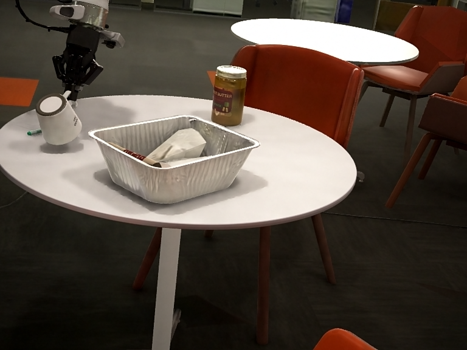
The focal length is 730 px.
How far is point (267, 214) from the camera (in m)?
1.53
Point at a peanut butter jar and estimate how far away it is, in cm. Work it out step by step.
Pixel: (227, 112)
Edge pixels: (225, 126), (230, 78)
Size in the image = √((230 - 225)² + (126 - 78)²) = 48 px
Real size ≈ 13.7 cm
Distance = focal length · real size / size in the image = 730 · 13.7 / 48 = 208.4 cm
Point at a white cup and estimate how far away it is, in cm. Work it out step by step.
Pixel: (55, 120)
Edge pixels: (52, 93), (66, 142)
Size in the image = √((66 - 52)² + (142 - 93)²) = 51 px
Real size ≈ 11.9 cm
Distance = focal length · real size / size in the image = 730 · 11.9 / 51 = 170.3 cm
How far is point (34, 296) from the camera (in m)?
2.50
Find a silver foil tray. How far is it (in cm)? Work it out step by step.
Pixel: (177, 178)
Edge pixels: (108, 170), (260, 144)
Size in the image = √((260 - 108)² + (170 - 144)²) = 154 px
Real size ≈ 33.7 cm
Distance = focal length · real size / size in the image = 730 · 33.7 / 154 = 159.7 cm
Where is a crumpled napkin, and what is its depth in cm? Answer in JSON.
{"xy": [172, 149], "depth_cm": 168.8}
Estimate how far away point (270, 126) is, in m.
2.09
